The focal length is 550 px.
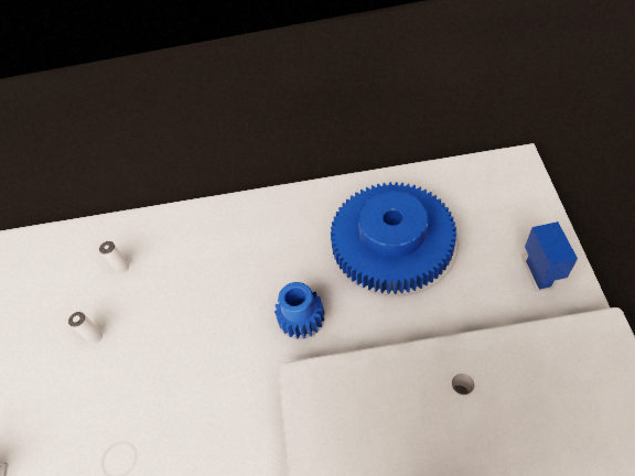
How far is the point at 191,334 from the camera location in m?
0.262

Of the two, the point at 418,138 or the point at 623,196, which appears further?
the point at 418,138

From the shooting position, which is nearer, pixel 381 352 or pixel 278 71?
pixel 381 352

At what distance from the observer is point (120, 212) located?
31.2 centimetres

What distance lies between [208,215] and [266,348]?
3.47 inches

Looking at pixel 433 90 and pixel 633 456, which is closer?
pixel 633 456

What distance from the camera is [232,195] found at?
0.310m

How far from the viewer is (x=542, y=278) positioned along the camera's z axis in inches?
9.59

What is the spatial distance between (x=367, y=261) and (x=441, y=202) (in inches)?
2.32

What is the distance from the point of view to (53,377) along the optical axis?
257 millimetres

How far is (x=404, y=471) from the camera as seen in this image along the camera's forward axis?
0.202 meters

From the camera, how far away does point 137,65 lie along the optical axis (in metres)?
0.397

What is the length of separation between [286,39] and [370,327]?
9.26 inches

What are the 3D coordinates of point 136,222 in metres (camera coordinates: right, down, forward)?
(-0.099, -0.008, 0.306)

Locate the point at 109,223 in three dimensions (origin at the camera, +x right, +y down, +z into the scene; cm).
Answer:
(-11.4, -0.7, 30.8)

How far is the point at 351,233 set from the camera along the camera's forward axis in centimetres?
27.4

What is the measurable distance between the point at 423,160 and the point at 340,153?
0.049m
